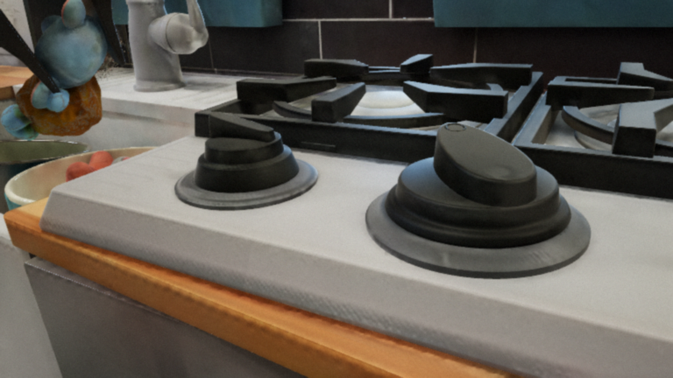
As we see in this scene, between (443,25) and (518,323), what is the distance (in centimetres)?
26.2

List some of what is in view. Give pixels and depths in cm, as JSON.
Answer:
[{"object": "stove knob", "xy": [482, 174], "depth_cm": 11.7}, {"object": "gray faucet lever", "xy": [193, 29], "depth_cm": 38.6}]

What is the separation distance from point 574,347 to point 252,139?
0.11m

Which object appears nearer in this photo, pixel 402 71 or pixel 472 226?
pixel 472 226

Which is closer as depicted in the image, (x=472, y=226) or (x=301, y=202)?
(x=472, y=226)

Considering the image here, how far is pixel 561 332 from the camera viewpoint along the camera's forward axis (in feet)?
0.32

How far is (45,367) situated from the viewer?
236mm

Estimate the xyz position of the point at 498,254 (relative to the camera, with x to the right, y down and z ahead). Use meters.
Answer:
(0.038, 0.015, 0.113)

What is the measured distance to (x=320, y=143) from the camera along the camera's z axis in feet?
0.65

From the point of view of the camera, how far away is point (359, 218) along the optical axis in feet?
0.47

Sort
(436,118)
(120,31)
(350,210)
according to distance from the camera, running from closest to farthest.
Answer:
(350,210), (436,118), (120,31)

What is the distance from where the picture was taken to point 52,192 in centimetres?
17.5

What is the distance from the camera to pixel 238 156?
0.520 ft

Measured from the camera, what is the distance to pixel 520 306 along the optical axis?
103 millimetres

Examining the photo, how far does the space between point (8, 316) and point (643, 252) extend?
26.8 cm

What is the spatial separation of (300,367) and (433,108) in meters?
0.12

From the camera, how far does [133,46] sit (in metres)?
0.41

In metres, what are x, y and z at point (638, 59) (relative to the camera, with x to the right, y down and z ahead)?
(0.184, -0.079, 0.297)
